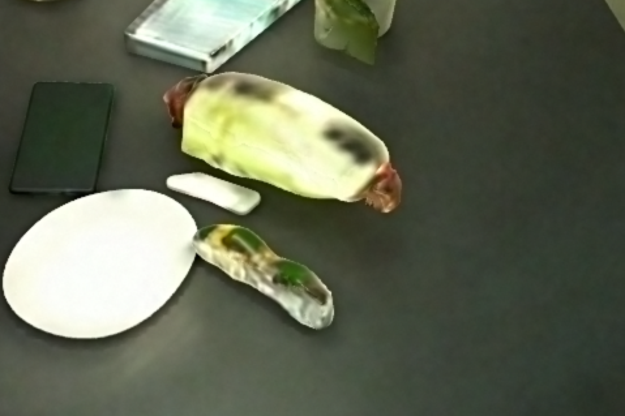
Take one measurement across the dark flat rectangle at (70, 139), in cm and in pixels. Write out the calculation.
Real span ~ 9.9 cm
Opposite edges: (22, 131), (105, 146)
Span in pixels = sqrt((105 - 22)**2 + (146 - 131)**2) = 84 px
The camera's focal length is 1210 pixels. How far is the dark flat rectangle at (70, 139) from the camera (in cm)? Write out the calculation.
Depth = focal length * real span / span in pixels = 1210 * 9.9 / 84 = 142.6 cm
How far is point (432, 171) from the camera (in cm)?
140.8
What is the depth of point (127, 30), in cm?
149.0
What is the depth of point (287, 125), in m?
1.285
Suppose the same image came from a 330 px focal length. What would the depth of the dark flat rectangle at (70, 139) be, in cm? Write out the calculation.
Depth = focal length * real span / span in pixels = 330 * 9.9 / 84 = 38.9 cm
